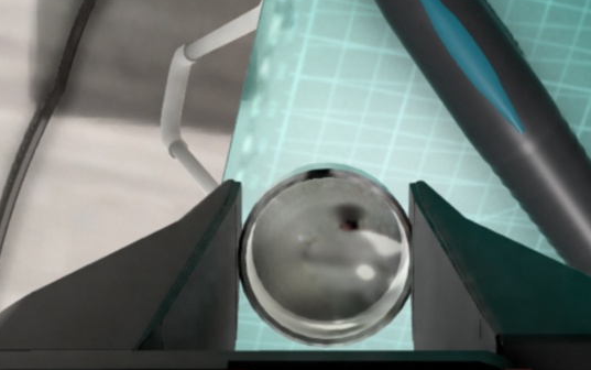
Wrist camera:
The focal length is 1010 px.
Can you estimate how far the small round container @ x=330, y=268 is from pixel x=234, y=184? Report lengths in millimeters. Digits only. 24
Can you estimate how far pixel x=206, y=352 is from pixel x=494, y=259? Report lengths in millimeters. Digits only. 45
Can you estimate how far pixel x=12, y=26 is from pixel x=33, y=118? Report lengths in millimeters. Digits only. 45
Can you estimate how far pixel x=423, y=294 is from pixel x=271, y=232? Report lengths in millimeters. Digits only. 37
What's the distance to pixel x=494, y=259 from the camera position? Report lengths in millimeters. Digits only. 131
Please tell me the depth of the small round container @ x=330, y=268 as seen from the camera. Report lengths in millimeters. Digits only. 185
